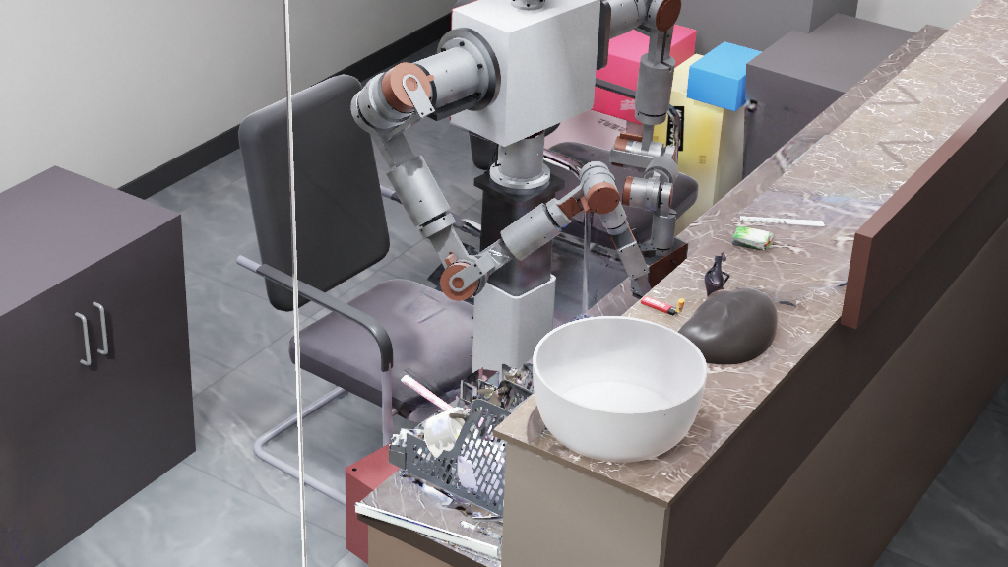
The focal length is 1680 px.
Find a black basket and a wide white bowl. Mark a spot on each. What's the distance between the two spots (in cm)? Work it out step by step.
Black basket: pixel (401, 456), depth ~ 342.5 cm
Wide white bowl: pixel (597, 366), depth ~ 314.8 cm
Offset across the image ~ 43.2 cm
Depth offset = 342.5 - 314.8 = 27.7 cm
Distance = sqrt(offset across the image**2 + depth offset**2) = sqrt(43.2**2 + 27.7**2) = 51.3 cm
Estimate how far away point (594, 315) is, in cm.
397.3
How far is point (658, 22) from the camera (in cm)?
378.1
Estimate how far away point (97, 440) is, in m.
4.329
